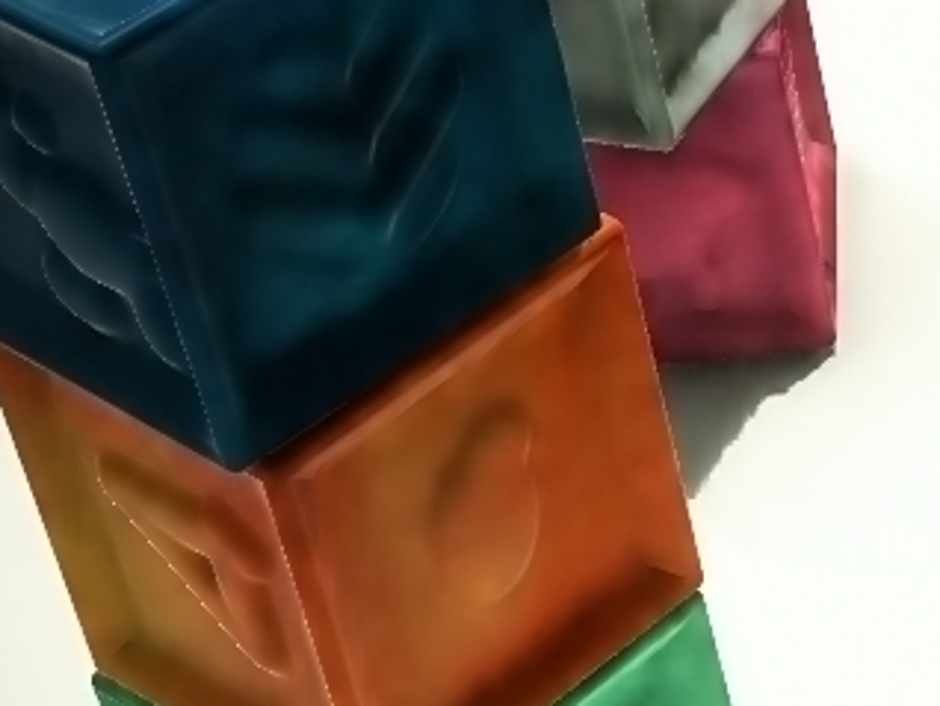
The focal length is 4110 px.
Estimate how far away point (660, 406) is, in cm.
47.7
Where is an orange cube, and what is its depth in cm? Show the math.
Pixel: (403, 609)
Opposite edges: (72, 605), (679, 464)
Size in pixels = sqrt((679 - 72)**2 + (605 - 464)**2) = 623 px
Physical size ~ 7.5 cm
Distance = focal length * physical size / size in pixels = 4110 * 7.5 / 623 = 49.5 cm
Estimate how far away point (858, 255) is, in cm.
63.9
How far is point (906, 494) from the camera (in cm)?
59.2
